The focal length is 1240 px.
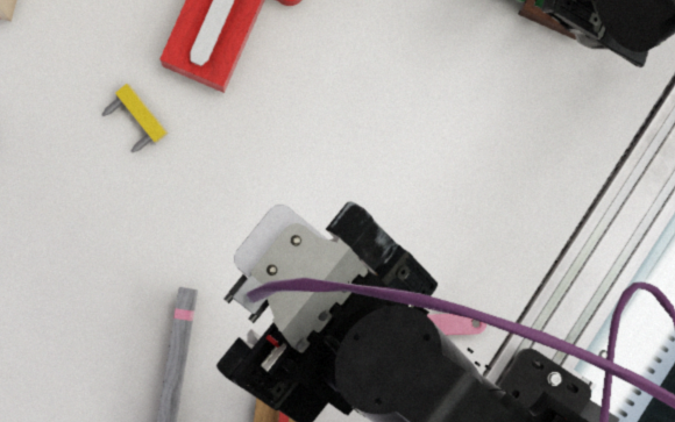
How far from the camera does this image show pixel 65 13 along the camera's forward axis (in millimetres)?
1061

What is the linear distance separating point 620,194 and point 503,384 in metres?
0.197

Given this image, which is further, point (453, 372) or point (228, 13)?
point (228, 13)

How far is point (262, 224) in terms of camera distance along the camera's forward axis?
2.132 feet

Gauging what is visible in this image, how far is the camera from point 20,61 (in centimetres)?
105.5

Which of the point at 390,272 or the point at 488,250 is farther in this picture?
the point at 488,250

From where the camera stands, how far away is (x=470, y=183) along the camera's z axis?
3.523 ft

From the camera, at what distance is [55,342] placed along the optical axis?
3.410ft

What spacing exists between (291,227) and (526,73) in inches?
19.39

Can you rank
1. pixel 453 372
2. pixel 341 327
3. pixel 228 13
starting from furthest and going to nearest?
pixel 228 13, pixel 341 327, pixel 453 372

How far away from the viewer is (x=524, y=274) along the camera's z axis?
1.071m

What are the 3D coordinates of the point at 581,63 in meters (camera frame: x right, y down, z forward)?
(0.211, -0.128, 1.088)

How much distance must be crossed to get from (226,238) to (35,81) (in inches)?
8.35

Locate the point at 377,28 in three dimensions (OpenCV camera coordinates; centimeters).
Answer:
(3.5, -15.8, 107.9)

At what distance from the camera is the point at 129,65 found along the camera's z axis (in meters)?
1.061

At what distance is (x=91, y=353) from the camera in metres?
1.041

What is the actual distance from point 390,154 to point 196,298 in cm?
20.8

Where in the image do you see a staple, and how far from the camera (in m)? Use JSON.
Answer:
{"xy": [141, 115], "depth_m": 1.046}
